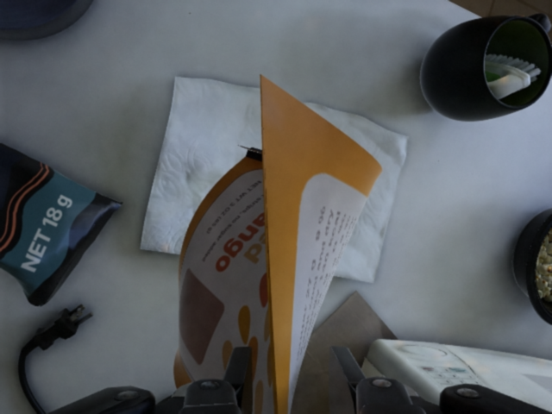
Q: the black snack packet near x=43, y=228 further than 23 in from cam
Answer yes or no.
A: no
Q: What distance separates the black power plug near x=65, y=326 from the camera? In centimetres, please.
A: 41.1 cm
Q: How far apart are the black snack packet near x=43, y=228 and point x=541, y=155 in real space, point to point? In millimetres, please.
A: 601 mm
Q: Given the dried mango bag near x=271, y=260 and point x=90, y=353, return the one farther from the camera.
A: point x=90, y=353
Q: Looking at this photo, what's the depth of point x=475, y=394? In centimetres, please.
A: 9.6 cm
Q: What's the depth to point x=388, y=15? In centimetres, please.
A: 48.2 cm
